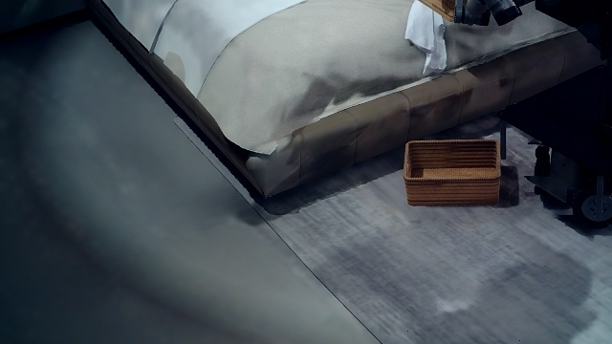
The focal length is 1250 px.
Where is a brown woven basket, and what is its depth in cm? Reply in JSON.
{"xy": [445, 168], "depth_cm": 461.3}
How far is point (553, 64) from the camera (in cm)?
480.9
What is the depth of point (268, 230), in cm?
442.2
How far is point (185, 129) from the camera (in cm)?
503.3
